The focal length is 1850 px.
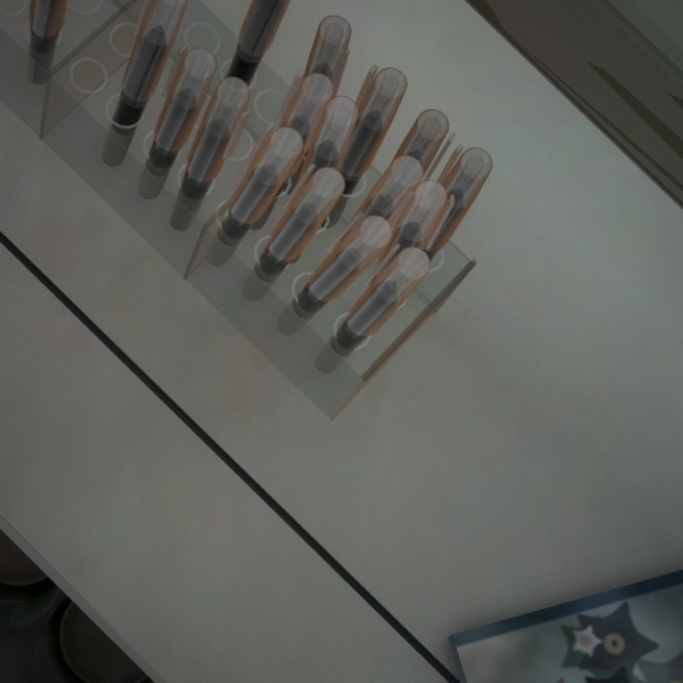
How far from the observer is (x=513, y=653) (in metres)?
0.669

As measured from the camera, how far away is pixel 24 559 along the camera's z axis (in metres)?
0.871

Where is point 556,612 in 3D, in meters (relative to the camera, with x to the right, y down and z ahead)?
(0.079, 0.099, 0.677)

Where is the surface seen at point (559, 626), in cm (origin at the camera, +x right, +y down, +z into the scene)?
(8.0, 10.4, 67.5)

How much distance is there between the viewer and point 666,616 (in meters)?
0.683

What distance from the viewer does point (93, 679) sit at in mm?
862

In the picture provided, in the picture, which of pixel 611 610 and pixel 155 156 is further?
pixel 611 610

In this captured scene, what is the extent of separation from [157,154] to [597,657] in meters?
0.241

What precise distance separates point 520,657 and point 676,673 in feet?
0.194

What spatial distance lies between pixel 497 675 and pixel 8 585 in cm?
29.2

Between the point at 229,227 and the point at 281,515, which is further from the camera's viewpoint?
the point at 229,227

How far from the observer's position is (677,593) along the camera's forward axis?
68.7 cm

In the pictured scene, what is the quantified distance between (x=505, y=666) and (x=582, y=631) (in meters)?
0.032

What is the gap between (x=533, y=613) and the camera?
675mm

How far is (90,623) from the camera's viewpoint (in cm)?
86.9

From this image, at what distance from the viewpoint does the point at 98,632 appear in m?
0.869

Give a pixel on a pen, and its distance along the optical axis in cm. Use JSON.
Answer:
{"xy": [227, 114], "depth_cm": 55.7}
